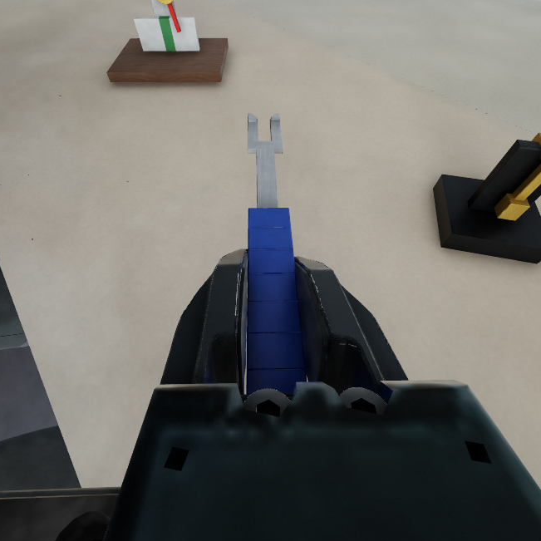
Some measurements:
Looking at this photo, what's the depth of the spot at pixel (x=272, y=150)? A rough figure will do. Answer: Approximately 14 cm
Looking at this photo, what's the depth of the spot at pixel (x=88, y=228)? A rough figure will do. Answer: Approximately 19 cm
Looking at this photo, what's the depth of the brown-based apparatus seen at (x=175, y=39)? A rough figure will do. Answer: Approximately 30 cm
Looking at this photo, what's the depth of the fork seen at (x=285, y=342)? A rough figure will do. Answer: Approximately 8 cm
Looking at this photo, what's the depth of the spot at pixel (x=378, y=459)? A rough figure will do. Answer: Approximately 3 cm
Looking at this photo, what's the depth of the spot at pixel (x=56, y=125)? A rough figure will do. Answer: Approximately 26 cm
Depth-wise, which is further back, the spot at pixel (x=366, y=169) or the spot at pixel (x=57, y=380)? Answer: The spot at pixel (x=366, y=169)
